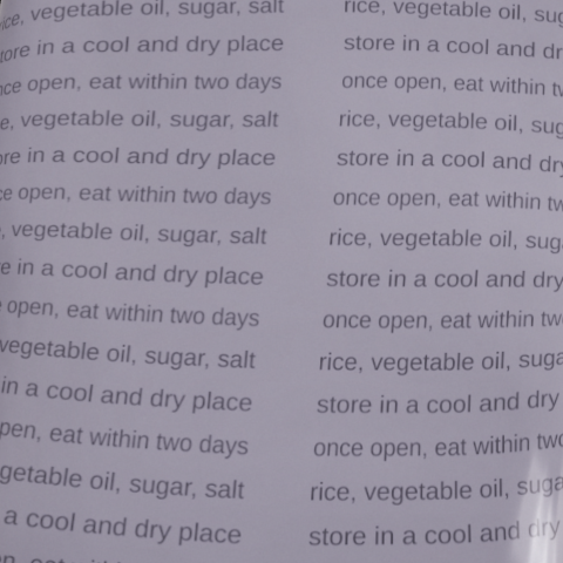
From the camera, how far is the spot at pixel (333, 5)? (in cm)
~10.7cm.
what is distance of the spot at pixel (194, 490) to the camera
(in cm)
~9.6cm.
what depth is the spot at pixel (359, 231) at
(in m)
~0.102m.
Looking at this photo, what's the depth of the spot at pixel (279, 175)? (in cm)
~10.3cm.
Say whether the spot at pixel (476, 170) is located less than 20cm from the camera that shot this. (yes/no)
Yes.
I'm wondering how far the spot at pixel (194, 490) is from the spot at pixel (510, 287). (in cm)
~4.2cm.
